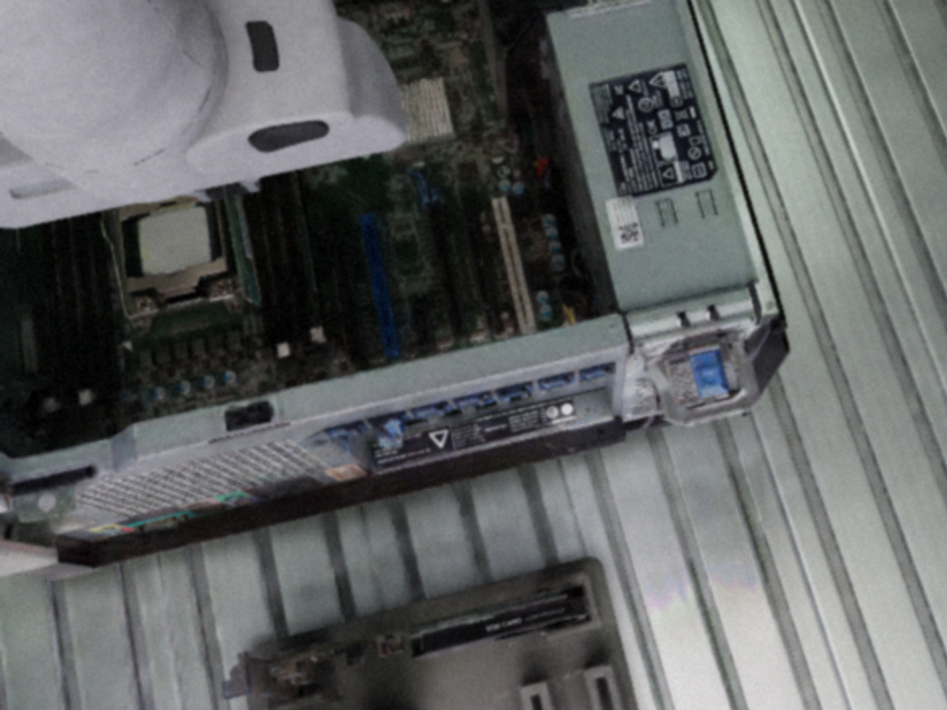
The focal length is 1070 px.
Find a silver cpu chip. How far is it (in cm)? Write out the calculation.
Position in the image: (170, 234)
Edge pixels: (138, 244), (214, 235)
Span in the image = sqrt((214 - 138)^2 + (244 - 235)^2) = 77 px
True span ≈ 4.4 cm
Distance from the camera = focal length * true span / span in the image = 1070 * 4.4 / 77 = 61.1 cm
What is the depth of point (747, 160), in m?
0.706
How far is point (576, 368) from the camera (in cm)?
50.4
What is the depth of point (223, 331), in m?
0.640
